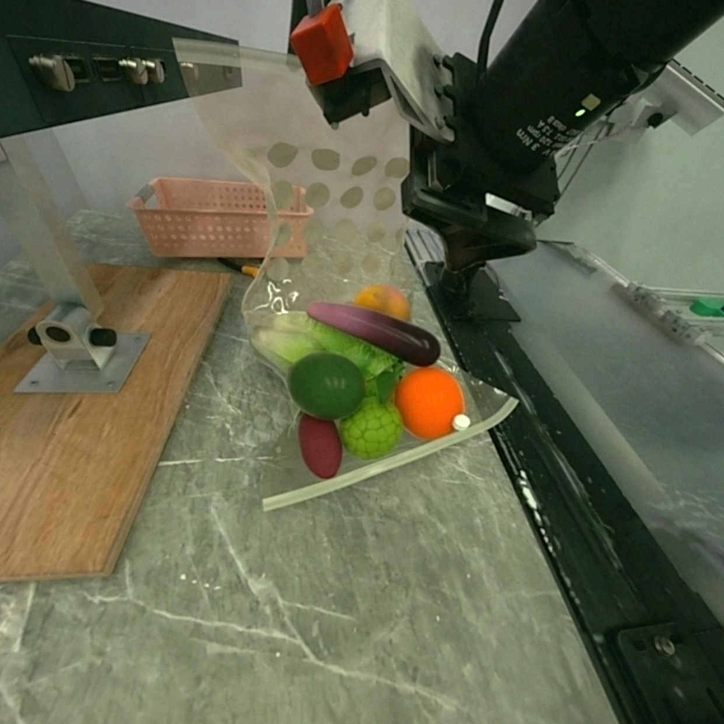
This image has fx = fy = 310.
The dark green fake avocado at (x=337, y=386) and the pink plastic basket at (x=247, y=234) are 41cm apart.
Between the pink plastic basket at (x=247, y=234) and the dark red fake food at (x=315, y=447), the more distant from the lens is the pink plastic basket.
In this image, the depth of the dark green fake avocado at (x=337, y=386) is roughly 28cm.
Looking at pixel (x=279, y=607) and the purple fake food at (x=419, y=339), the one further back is the purple fake food at (x=419, y=339).
